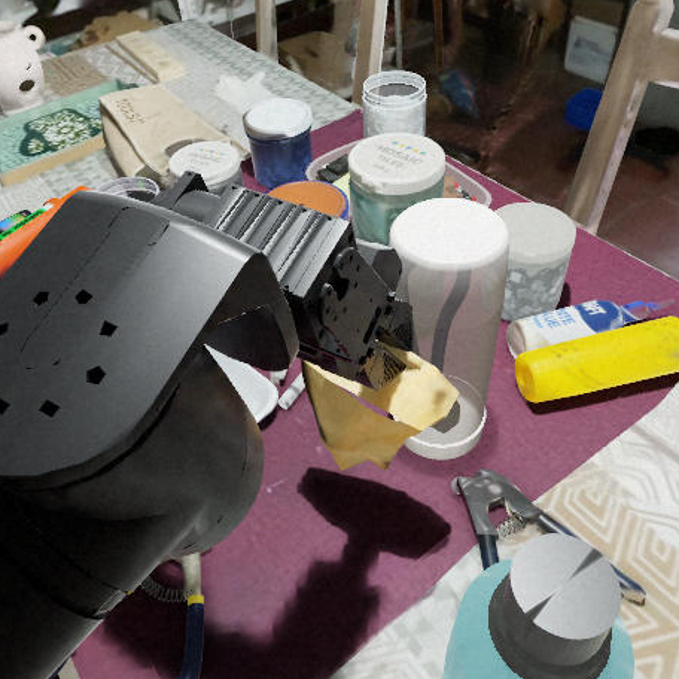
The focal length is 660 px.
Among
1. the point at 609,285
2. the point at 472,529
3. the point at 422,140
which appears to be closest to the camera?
the point at 472,529

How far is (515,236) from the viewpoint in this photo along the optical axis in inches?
30.02

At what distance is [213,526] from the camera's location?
0.263 meters

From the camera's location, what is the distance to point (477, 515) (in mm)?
633

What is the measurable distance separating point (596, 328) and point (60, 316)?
2.206 ft

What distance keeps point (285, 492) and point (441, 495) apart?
0.517 feet

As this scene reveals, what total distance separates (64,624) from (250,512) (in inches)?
17.77

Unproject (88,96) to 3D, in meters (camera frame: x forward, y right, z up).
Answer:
(1.330, -0.517, 0.502)

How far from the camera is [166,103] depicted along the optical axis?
43.60 inches

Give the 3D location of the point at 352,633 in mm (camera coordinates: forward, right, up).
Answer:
(582, 11, -252)

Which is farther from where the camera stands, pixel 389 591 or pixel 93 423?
pixel 389 591

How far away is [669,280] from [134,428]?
0.843 metres

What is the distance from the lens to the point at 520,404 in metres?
0.739

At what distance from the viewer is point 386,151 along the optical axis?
680 mm

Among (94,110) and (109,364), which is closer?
(109,364)

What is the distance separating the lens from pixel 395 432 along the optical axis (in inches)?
21.04

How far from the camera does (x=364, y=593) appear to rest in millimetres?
605
